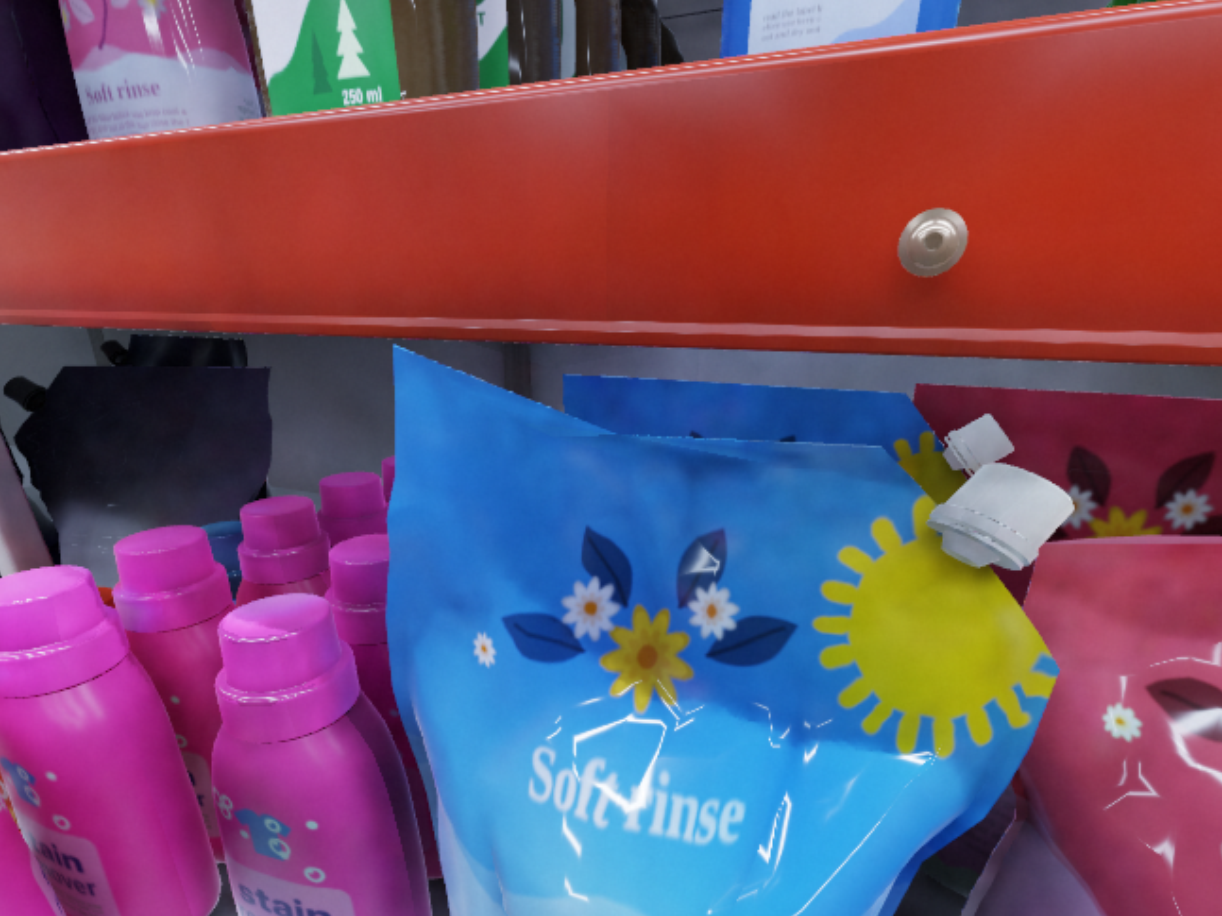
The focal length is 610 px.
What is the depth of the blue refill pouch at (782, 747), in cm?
17.0
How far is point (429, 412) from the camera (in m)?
0.156
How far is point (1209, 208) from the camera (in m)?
0.091
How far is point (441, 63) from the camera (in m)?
0.167
